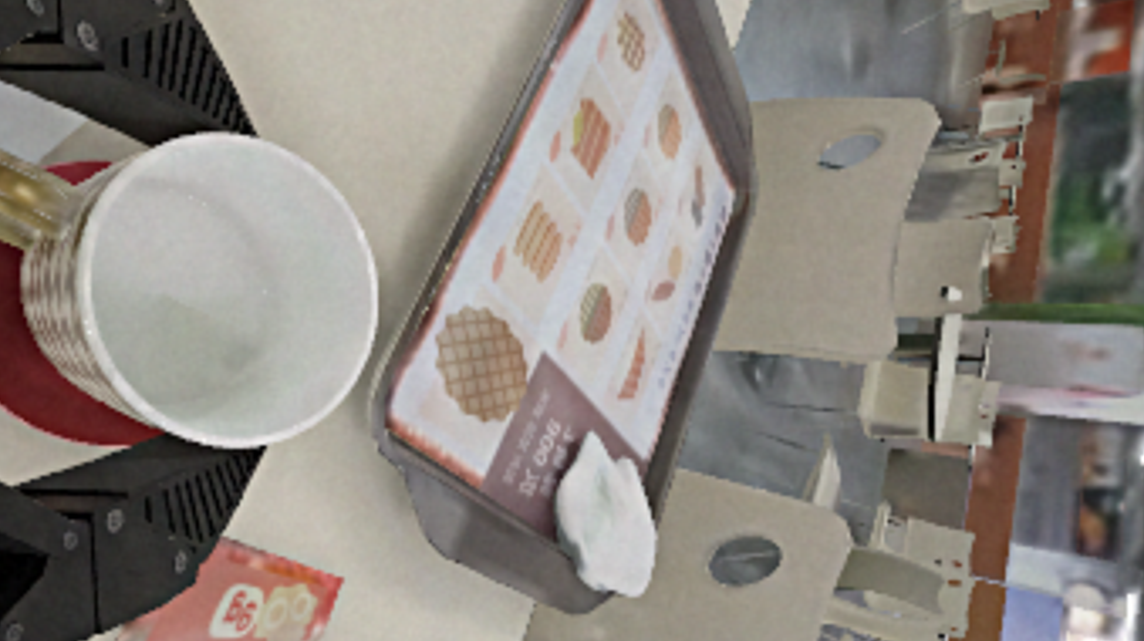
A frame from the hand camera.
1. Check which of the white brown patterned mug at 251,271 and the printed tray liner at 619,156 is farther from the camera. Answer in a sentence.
Ranking the white brown patterned mug at 251,271 and the printed tray liner at 619,156 by depth, the farther comes out as the printed tray liner.
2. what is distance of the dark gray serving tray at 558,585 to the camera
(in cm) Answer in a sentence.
Measured from the camera, the dark gray serving tray at 558,585 is 38.5 centimeters away.
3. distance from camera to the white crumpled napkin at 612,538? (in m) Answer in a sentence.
The z-distance from the camera to the white crumpled napkin at 612,538 is 0.399 meters.
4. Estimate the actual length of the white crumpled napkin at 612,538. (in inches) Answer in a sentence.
At full length, the white crumpled napkin at 612,538 measures close to 4.2 inches.
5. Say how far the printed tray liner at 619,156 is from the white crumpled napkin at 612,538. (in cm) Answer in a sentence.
Going straight from the printed tray liner at 619,156 to the white crumpled napkin at 612,538 covers 24.8 centimeters.
